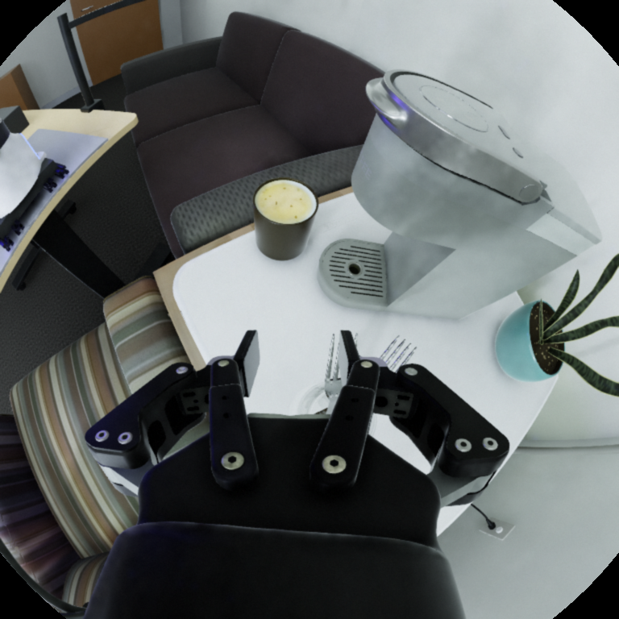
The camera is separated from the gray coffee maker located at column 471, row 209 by 175 millimetres.
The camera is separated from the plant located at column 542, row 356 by 337 millimetres.
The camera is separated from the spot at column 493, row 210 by 170 millimetres.
